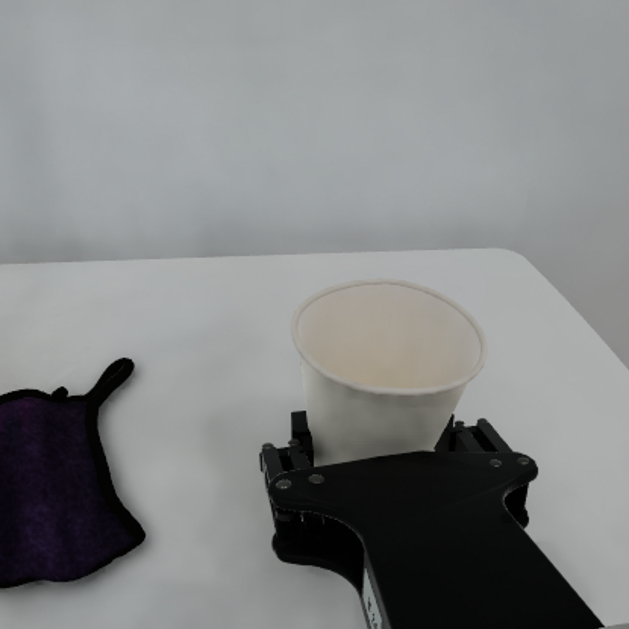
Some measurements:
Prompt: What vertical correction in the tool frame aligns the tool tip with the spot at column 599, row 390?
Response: Down: 14 millimetres.

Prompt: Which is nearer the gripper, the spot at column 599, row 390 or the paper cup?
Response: The paper cup.

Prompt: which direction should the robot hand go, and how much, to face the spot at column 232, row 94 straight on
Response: Left: 76 millimetres, up: 212 millimetres.

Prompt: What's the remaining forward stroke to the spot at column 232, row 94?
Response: 204 millimetres.

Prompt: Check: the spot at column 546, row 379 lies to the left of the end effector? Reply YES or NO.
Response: NO.

